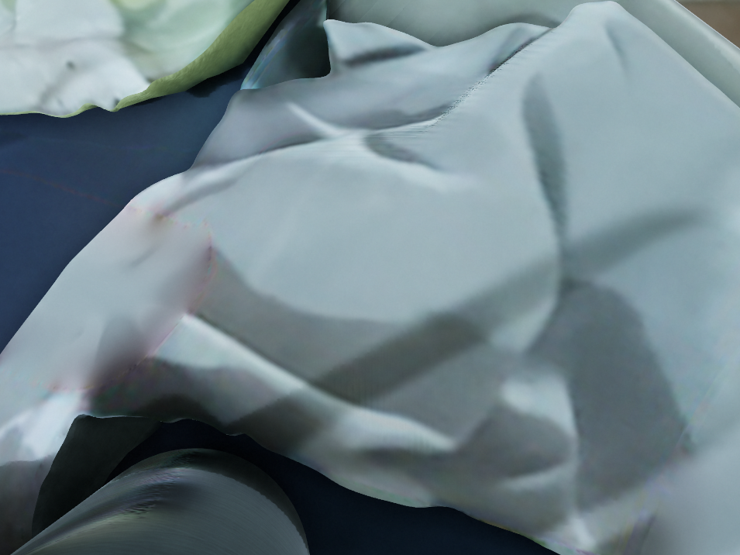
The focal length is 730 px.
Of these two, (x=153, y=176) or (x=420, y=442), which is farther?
(x=153, y=176)

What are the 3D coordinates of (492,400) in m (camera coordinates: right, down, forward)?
(0.036, 0.036, 0.221)

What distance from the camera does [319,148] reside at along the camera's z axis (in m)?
0.219

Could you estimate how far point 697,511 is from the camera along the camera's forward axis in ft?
0.798

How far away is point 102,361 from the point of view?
191mm

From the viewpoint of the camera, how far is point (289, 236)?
202mm

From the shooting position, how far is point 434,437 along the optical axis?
210mm

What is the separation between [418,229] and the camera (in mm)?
209

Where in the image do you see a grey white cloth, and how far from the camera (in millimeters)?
(635, 427), 238 millimeters

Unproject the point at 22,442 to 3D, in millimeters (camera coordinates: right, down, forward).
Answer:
(-89, 42, 186)

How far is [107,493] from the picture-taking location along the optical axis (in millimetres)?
161

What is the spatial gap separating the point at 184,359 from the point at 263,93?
88mm

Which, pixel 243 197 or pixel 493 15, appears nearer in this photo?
pixel 243 197

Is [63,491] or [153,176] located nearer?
[63,491]

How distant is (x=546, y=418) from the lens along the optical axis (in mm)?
230

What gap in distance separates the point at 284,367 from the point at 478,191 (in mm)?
77

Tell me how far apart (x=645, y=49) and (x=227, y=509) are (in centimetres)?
20.3

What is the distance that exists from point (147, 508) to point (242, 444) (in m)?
0.110
